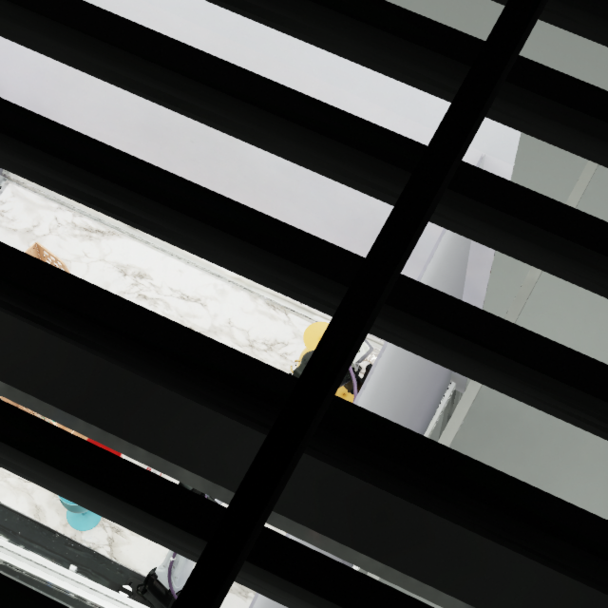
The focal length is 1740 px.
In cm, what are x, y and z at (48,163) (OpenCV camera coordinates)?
(-25.4, -13.9, 172.7)

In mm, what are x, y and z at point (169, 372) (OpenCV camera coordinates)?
(-127, 65, 1638)

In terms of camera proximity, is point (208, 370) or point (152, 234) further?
point (152, 234)

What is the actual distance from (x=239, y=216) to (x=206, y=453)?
0.231 m

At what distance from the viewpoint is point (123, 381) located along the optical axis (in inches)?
66.12

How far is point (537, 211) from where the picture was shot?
1.685 meters

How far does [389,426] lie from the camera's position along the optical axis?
1.579 m

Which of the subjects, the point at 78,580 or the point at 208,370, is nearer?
the point at 208,370

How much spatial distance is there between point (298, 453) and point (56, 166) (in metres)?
0.404

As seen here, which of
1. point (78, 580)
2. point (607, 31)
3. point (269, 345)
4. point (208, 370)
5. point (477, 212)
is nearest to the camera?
point (208, 370)

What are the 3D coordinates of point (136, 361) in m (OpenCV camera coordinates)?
(-0.160, 0.055, 1.654)

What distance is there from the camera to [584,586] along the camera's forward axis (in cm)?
159.0

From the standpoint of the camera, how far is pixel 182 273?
159.07 inches

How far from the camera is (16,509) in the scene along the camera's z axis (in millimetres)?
3768

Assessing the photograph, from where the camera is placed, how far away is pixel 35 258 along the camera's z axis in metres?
1.655

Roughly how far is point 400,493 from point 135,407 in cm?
26.8

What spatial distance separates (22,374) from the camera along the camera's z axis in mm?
1681

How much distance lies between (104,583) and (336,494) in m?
2.153

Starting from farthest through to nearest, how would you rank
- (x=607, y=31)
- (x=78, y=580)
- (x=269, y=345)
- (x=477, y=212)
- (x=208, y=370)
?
1. (x=269, y=345)
2. (x=78, y=580)
3. (x=607, y=31)
4. (x=477, y=212)
5. (x=208, y=370)

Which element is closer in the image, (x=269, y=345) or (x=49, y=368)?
(x=49, y=368)

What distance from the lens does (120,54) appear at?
1778mm

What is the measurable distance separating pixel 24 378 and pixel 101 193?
0.200m

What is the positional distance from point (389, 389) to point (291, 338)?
811mm
